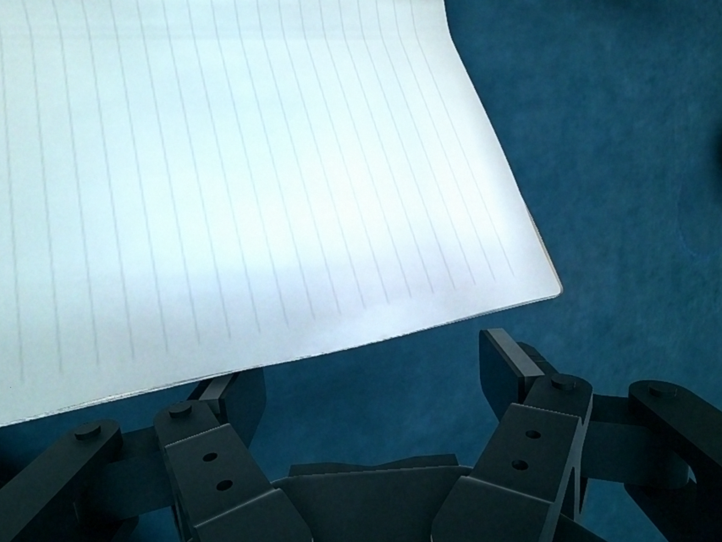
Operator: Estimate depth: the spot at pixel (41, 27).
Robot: 13.9 cm, roughly.
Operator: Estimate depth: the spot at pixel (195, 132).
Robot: 14.2 cm, roughly.
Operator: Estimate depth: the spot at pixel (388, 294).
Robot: 14.0 cm, roughly.
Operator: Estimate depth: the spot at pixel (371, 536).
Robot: 6.5 cm, roughly.
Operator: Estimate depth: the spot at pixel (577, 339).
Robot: 27.0 cm, roughly.
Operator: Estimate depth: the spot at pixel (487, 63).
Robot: 22.2 cm, roughly.
